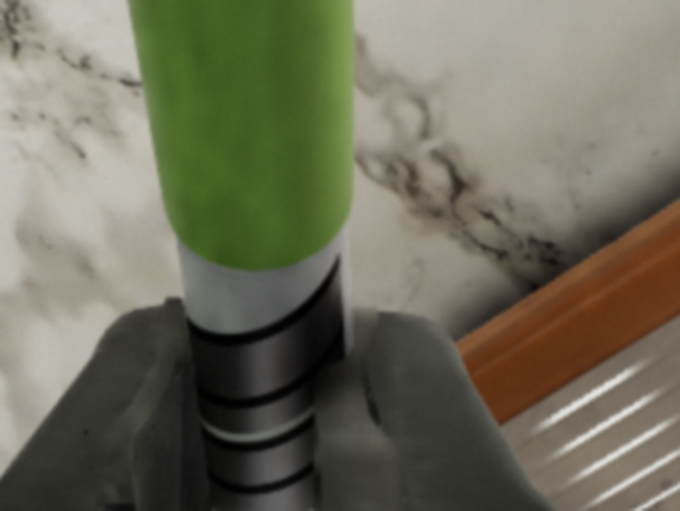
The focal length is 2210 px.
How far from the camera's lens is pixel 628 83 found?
1.415 ft

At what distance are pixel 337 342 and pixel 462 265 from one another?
0.33 m

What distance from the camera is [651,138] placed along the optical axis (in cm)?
44.2

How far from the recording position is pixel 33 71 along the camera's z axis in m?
0.41

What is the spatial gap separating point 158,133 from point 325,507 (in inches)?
0.87

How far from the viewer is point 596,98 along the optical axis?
0.43 m

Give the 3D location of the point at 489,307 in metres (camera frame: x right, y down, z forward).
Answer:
(0.032, 0.011, 0.470)

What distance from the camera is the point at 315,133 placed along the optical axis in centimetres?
11.5

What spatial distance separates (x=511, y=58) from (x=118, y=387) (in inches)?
11.81

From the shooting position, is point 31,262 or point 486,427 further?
point 31,262

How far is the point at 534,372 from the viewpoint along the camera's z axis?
45.2 centimetres

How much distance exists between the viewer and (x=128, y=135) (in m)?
0.42

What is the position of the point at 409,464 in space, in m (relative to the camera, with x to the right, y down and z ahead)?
(0.004, 0.011, 0.116)

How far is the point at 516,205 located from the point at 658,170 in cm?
3.0

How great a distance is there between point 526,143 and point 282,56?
0.33m

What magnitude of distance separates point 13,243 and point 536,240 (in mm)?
107

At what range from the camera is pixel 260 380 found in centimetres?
13.4

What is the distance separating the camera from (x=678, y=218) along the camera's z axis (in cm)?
43.3

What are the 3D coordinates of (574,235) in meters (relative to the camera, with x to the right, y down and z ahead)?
(0.049, -0.004, 0.458)
